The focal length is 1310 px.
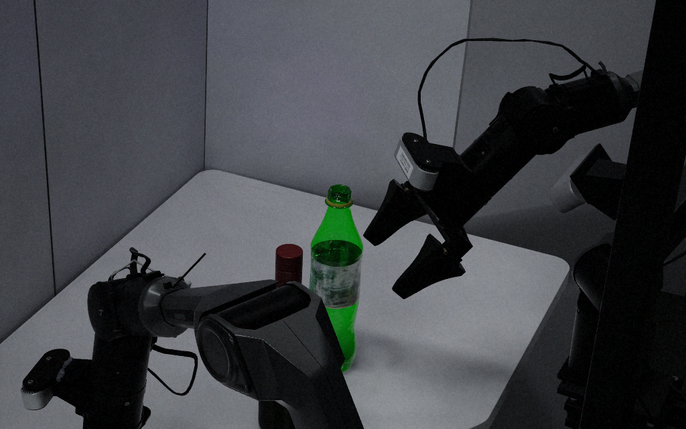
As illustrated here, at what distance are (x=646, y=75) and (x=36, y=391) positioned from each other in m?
0.684

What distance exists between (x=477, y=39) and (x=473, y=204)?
0.573 feet

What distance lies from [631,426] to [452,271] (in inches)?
12.84

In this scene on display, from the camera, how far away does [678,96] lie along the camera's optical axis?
1.043 m

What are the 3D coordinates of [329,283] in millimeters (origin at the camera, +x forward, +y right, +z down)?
(1559, -15, 82)

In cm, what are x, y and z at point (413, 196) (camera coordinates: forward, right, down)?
(147.8, 7.9, -2.1)

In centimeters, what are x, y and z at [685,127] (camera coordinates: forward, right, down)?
(106.4, 27.7, -7.1)

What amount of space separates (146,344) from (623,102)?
55.8 centimetres

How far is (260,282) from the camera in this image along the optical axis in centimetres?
114.0

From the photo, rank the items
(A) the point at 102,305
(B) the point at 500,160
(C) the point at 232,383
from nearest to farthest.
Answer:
(C) the point at 232,383
(A) the point at 102,305
(B) the point at 500,160

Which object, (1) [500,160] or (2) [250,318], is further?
(1) [500,160]

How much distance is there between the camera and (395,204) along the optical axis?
1474 mm

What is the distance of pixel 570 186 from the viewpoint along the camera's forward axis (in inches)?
44.26

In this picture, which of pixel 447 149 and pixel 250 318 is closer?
pixel 250 318

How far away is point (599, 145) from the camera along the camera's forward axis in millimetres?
1177

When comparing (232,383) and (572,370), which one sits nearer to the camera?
(232,383)

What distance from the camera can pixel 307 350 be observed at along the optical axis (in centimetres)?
105.2

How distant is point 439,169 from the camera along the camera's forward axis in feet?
4.440

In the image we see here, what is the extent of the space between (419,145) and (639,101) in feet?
1.181

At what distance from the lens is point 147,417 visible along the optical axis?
1410 mm

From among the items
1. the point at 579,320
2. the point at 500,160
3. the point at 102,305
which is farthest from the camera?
the point at 579,320

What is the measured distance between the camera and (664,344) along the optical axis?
9.857ft

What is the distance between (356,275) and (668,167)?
564mm
